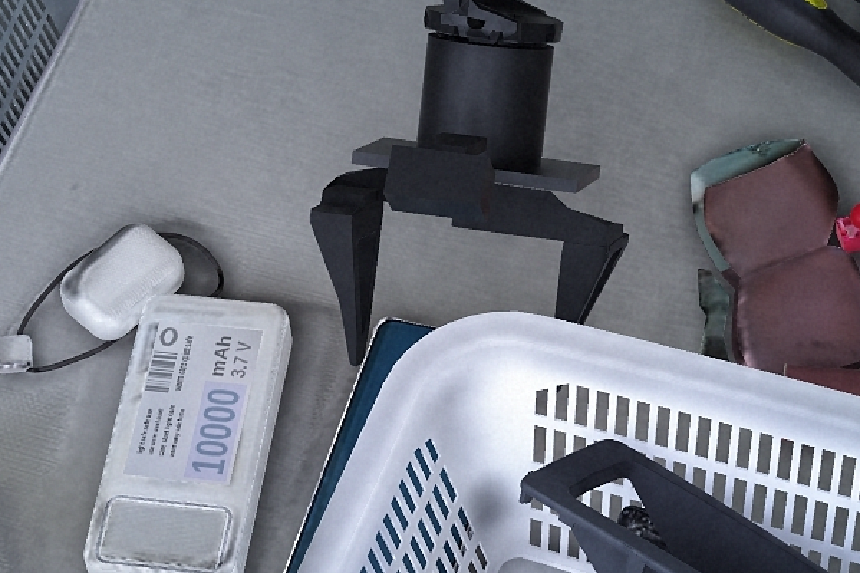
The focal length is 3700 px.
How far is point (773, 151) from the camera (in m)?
1.763
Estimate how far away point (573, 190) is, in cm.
162.7
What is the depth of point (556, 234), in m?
1.632
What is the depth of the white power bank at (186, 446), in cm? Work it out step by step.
Physical size ≈ 7.2 cm
Endpoints: (113, 431), (266, 464)
Size in the image = √((266 - 113)² + (464 - 431)²) = 157 px
Depth = focal length · physical size / size in the image = 3700 · 7.2 / 157 = 169.7 cm
